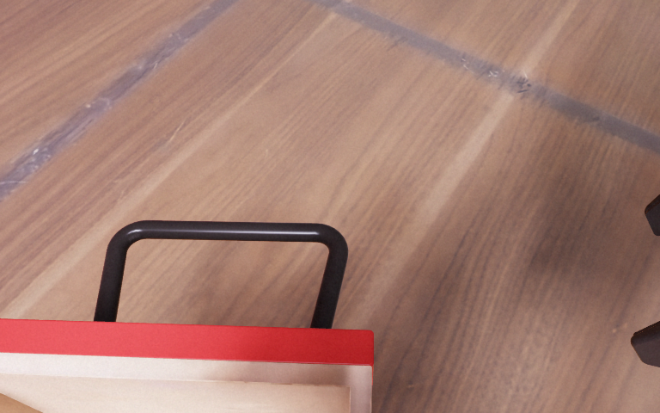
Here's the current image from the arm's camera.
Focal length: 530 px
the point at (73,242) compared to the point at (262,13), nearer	the point at (73,242)
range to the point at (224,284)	13.2 inches
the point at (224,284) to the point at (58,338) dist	7.7 inches
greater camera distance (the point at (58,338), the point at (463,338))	the point at (463,338)
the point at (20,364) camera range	5.4 inches
